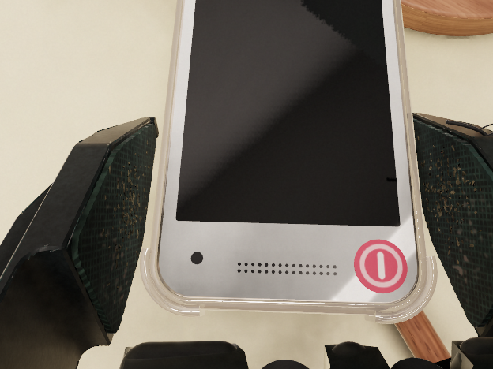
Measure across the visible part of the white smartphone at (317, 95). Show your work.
True size ≈ 6.3 cm
Edges: (166, 90), (410, 99)
Apparent size = √((410 − 166)² + (99 − 90)²) = 244 px
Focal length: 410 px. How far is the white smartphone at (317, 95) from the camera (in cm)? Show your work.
Distance = focal length × true size ÷ apparent size = 410 × 6.3 ÷ 244 = 10.6 cm
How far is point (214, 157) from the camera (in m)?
0.098
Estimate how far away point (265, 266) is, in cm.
9.0
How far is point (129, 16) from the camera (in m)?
0.202
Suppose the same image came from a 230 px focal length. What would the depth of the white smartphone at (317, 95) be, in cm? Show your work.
Distance = focal length × true size ÷ apparent size = 230 × 6.3 ÷ 244 = 5.9 cm
